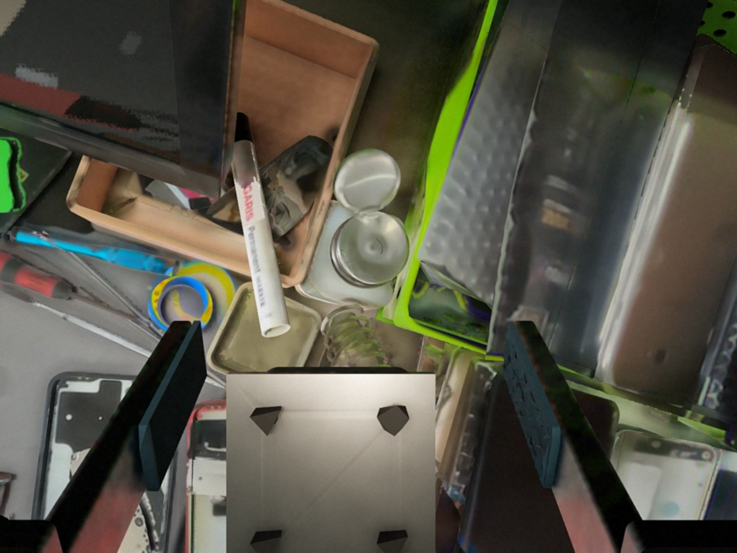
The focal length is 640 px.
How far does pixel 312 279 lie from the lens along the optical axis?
0.352m

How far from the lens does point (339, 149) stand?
1.165ft

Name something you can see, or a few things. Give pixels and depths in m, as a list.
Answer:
- blue screwdriver (149, 265): 0.369 m
- blue solder wire roll (186, 281): 0.366 m
- white permanent marker (267, 296): 0.314 m

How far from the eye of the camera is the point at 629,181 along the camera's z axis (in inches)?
14.45

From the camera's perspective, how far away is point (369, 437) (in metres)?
0.082

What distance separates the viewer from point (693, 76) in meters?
0.365

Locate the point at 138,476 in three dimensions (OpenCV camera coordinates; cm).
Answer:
(-5.5, 4.8, 15.2)

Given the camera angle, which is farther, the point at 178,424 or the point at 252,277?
the point at 252,277

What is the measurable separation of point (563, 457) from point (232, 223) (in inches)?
10.69

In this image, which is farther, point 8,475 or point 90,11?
point 8,475

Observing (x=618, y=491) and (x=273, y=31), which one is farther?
(x=273, y=31)

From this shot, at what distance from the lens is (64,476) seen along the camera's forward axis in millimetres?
358

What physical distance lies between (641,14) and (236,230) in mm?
266

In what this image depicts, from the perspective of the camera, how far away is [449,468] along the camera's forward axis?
0.331 meters

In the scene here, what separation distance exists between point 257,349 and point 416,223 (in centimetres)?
12.2

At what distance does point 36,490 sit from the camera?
13.76 inches

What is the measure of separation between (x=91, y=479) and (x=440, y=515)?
0.763ft

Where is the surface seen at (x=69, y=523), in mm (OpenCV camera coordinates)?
(-57, 47, 122)
